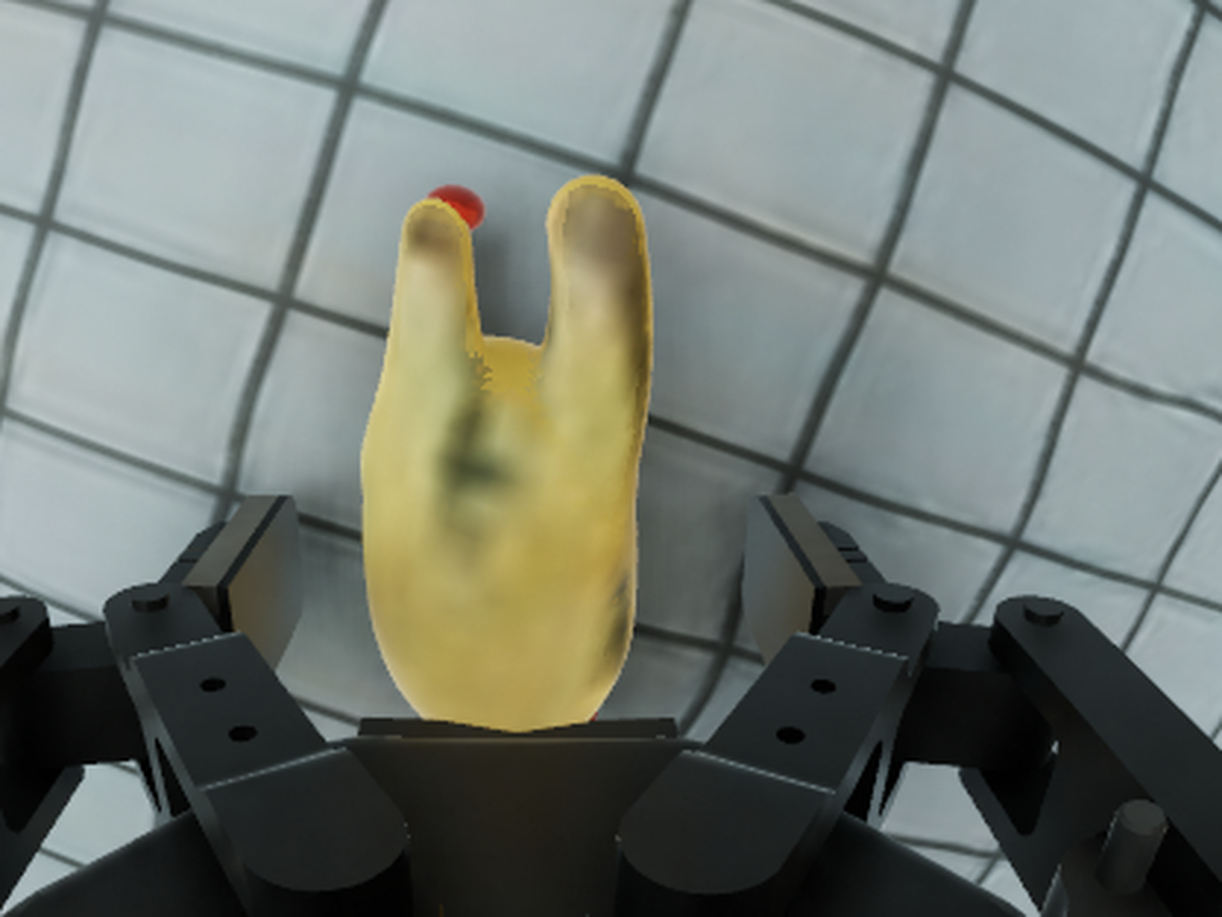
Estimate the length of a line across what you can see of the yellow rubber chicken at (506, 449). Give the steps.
Actual size ~ 4.0 cm
Edges: (363, 440), (638, 459)
Apparent size = sqrt((638 - 363)**2 + (459 - 440)**2) = 276 px
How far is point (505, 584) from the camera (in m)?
0.128
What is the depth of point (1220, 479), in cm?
16.5
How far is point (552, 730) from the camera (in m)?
0.089
